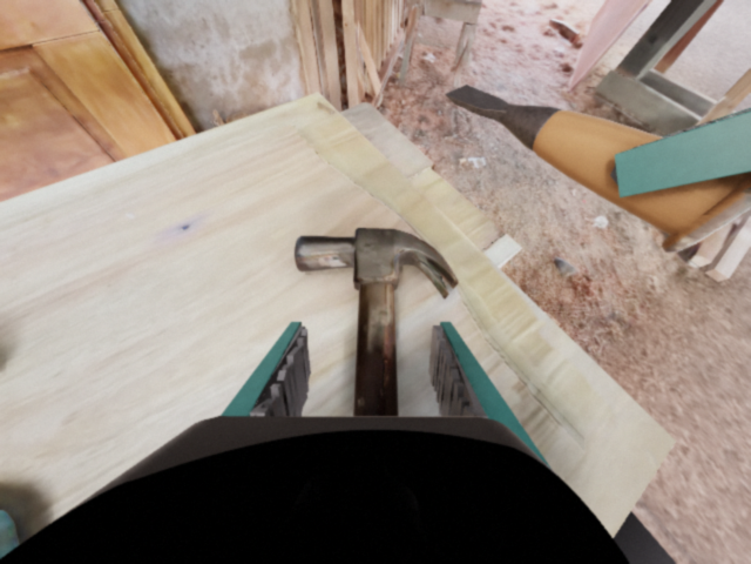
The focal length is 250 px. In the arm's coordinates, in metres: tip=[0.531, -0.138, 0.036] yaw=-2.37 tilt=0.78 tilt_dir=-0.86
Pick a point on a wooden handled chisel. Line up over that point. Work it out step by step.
Wooden handled chisel: at (554, 136)
Where the gripper would land: (366, 364)
Error right in the picture ~ 0.120 m
Error up in the picture ~ 0.138 m
Picture right, in the arm's axes = (cos(yaw), sin(yaw)) = (cos(-2.37), sin(-2.37)) = (-0.717, -0.697)
Picture up, in the arm's axes = (-sin(yaw), cos(yaw)) = (0.697, -0.717)
Move = error right * picture right + error up * picture up = 0.120 * (-0.717, -0.697) + 0.138 * (0.697, -0.717) = (0.010, -0.183) m
New position = tip + move = (0.531, -0.138) + (0.010, -0.183) = (0.541, -0.321) m
Distance to move = sqrt(0.010**2 + (-0.183)**2) = 0.183 m
Lined up before moving (within 0.02 m)? 0.183 >= 0.02, so no
